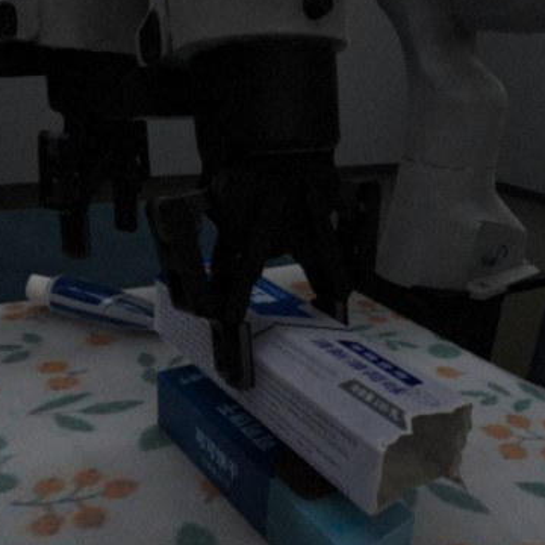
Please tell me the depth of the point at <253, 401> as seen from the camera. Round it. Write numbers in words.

thirty-five centimetres

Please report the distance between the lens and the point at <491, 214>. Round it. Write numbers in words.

seventy-five centimetres

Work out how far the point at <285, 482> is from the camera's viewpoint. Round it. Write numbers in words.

thirty-four centimetres

